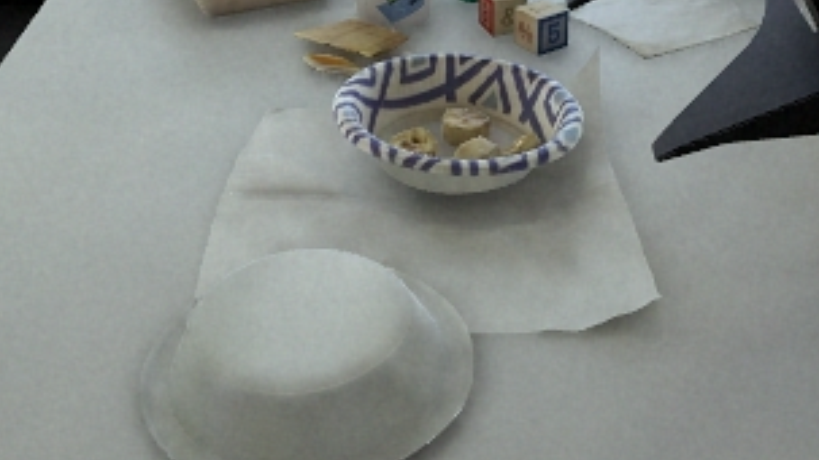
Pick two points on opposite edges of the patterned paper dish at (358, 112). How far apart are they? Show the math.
True size ≈ 14.7 cm
Edge pixels: (335, 124), (583, 124)
Size in pixels = 583 - 335 = 248 px
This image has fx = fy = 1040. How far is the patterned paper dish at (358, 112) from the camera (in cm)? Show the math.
Depth = focal length * true size / size in pixels = 1040 * 14.7 / 248 = 61.6 cm
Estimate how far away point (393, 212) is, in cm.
59.3
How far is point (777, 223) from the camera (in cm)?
58.2
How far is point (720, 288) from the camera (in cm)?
53.2
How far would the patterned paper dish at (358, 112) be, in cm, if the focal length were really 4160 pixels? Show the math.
Depth = focal length * true size / size in pixels = 4160 * 14.7 / 248 = 246.6 cm
